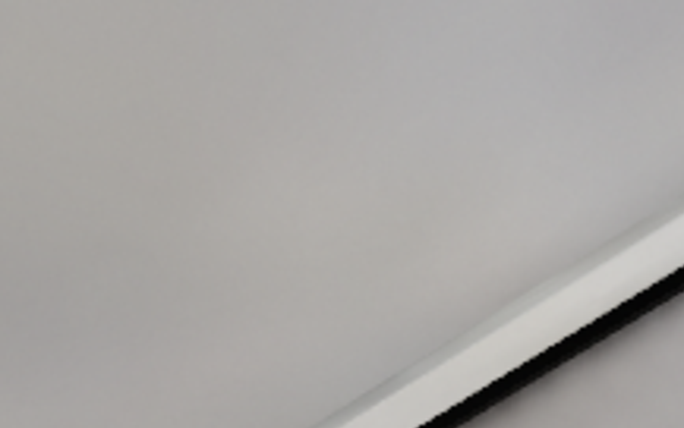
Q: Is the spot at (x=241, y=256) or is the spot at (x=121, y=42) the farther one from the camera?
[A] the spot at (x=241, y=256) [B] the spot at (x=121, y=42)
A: A
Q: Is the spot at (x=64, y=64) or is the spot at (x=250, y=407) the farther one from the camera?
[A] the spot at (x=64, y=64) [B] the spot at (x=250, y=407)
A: B
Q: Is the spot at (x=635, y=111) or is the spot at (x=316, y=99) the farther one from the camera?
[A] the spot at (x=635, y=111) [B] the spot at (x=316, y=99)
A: A
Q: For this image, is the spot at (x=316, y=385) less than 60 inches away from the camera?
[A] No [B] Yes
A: B
